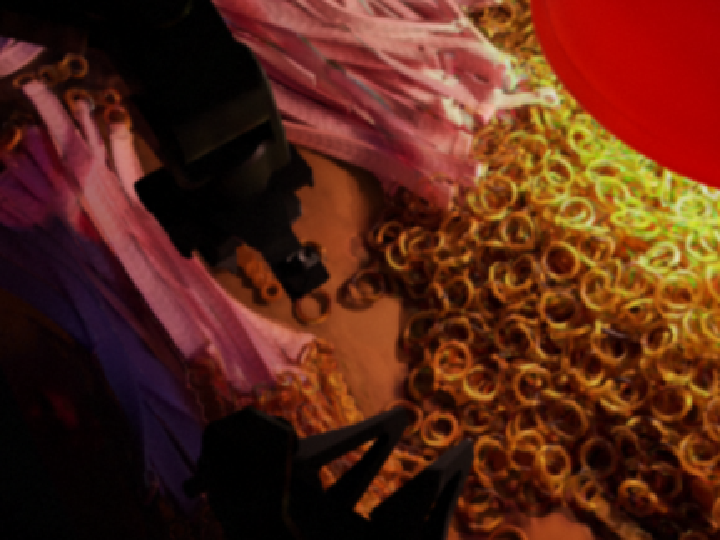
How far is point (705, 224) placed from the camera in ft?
2.177

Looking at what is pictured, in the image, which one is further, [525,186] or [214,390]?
[525,186]

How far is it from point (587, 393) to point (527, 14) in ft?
1.127

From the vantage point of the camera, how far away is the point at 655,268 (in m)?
0.651

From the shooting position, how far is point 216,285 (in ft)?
2.264

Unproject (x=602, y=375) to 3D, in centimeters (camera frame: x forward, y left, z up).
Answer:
(64.8, -16.8, -7.3)

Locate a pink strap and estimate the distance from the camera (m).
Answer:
(473, 107), 0.752 m

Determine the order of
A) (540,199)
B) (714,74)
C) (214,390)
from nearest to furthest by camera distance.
(714,74) < (214,390) < (540,199)

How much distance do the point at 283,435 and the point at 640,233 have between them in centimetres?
39.6

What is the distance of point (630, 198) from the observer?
0.699 meters

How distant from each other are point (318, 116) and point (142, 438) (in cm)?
29.6

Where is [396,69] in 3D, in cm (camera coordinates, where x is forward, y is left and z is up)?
(77.0, -3.0, 15.9)

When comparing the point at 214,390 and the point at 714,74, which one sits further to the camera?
the point at 214,390

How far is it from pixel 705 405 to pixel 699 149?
200 millimetres

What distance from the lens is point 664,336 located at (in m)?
0.633

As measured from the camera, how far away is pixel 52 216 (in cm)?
72.6

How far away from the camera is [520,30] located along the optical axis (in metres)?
0.803

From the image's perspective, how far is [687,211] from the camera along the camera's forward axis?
0.687 metres
